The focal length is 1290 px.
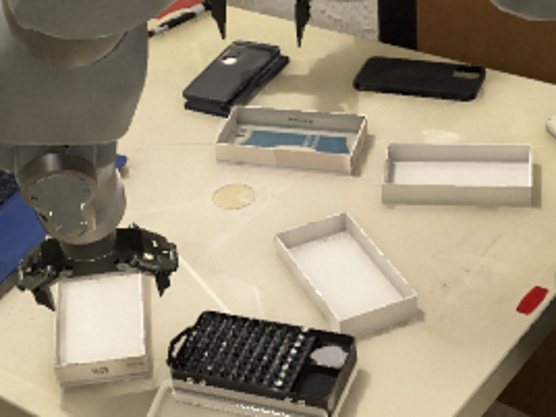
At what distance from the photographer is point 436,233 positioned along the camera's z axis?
139.7cm

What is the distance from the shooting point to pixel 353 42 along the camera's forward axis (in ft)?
5.775

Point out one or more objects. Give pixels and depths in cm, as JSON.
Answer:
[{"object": "dark smartphone", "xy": [237, 69], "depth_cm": 169.3}, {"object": "black screwdriver bit case", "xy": [249, 380], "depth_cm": 117.9}, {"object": "black phone case", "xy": [424, 75], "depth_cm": 164.6}, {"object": "open white box", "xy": [343, 289], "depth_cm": 132.6}]

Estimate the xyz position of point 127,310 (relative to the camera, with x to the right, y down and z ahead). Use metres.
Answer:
(-0.156, 0.106, 1.327)

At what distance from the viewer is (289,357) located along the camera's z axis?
3.883 ft

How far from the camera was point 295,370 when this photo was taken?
3.891 feet

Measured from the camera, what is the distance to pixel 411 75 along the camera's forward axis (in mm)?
1648

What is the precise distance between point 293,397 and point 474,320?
0.739ft

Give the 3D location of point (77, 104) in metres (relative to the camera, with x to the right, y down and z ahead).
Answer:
(-0.124, -0.064, 0.797)

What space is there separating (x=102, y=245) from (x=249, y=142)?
50.7 centimetres

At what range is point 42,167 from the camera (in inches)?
36.51

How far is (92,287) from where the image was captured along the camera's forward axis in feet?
4.472

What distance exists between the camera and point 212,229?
56.45 inches
